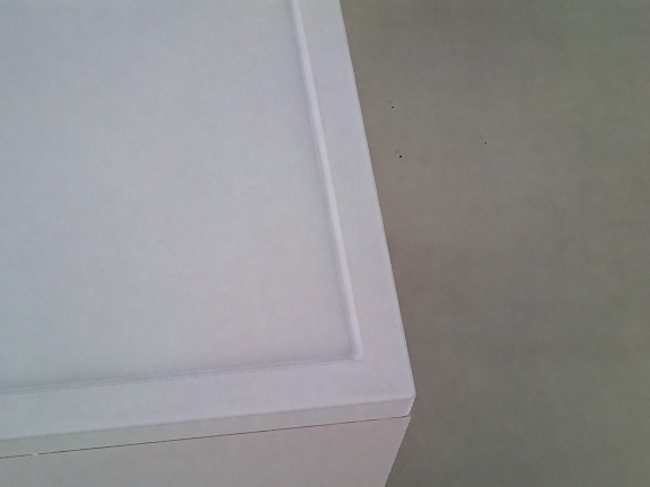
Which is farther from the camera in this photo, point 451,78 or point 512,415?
point 451,78

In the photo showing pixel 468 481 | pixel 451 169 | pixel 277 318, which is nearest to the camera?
pixel 277 318

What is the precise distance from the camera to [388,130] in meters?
1.19

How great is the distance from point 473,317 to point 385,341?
0.923 feet

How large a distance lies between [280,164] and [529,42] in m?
0.37

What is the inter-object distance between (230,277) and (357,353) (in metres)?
0.06

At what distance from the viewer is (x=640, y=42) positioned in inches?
48.76

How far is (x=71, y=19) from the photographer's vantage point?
3.030 feet

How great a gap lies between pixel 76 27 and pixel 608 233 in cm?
38.0

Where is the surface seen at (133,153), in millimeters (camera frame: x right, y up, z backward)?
(-82, 39, -895)

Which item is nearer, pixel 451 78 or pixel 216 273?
pixel 216 273

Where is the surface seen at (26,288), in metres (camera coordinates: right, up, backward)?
(-0.123, -0.018, -0.859)

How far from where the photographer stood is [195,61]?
92.1 centimetres

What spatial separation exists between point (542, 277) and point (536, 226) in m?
0.03

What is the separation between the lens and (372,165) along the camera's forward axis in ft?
3.86

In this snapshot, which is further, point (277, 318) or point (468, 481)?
point (468, 481)

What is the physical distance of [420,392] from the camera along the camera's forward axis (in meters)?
1.11

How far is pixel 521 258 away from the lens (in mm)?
1160

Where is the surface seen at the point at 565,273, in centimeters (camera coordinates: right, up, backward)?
(13.4, -1.7, -115.9)

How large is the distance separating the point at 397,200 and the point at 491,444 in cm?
15.3

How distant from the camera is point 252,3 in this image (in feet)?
3.08

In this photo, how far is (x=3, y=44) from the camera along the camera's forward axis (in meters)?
0.91

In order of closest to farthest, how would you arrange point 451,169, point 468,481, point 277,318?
point 277,318 < point 468,481 < point 451,169
